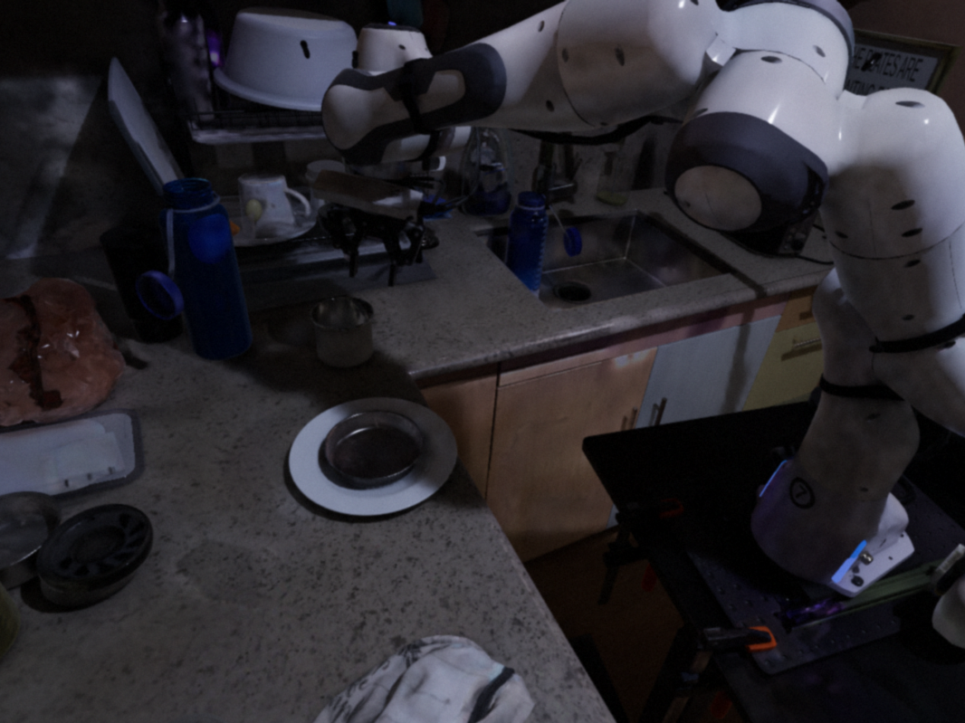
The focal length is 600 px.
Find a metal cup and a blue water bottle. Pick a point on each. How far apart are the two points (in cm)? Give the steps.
Metal cup: at (343, 318), depth ≈ 103.7 cm
Blue water bottle: at (191, 252), depth ≈ 84.9 cm
Difference in the image plane ≈ 18.0 cm
Depth difference = 103.7 - 84.9 = 18.8 cm
Total distance = sqrt(difference in the image plane^2 + depth difference^2) = sqrt(18.0^2 + 18.8^2) = 26.0 cm
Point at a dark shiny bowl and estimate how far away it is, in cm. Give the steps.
Pixel: (358, 460)
Edge pixels: (326, 460), (423, 436)
Apparent size = sqrt((423 - 326)^2 + (460 - 436)^2) = 100 px
Real size ≈ 13.2 cm
Depth = focal length * real size / apparent size = 600 * 13.2 / 100 = 79.2 cm
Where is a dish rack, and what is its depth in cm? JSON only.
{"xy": [254, 121], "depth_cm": 111.8}
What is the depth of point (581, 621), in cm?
160.7
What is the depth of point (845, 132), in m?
0.453
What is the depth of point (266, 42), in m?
0.968
